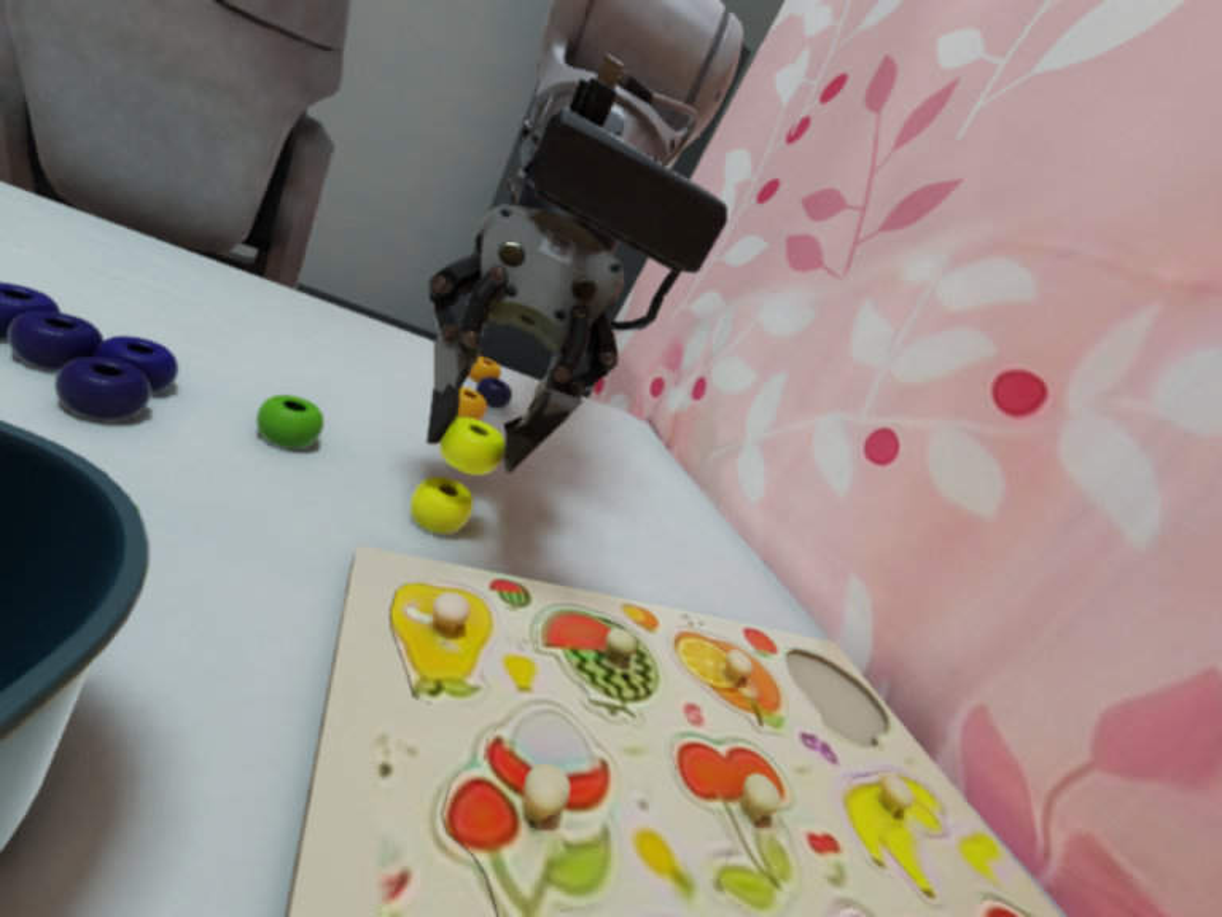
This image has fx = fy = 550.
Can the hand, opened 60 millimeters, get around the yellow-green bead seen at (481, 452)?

yes

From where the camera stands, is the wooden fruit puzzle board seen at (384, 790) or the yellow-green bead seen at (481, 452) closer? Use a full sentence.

In the depth comparison of the wooden fruit puzzle board seen at (384, 790) and the yellow-green bead seen at (481, 452), the closer one is the wooden fruit puzzle board.

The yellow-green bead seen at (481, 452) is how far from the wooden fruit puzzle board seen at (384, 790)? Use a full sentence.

The direct distance between the wooden fruit puzzle board seen at (384, 790) and the yellow-green bead seen at (481, 452) works out to 146 millimeters.

